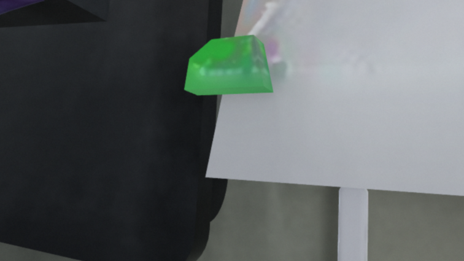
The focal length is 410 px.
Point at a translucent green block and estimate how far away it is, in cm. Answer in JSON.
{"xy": [221, 77], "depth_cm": 32.1}
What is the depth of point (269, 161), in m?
0.318
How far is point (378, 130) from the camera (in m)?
0.283
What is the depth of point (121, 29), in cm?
48.9
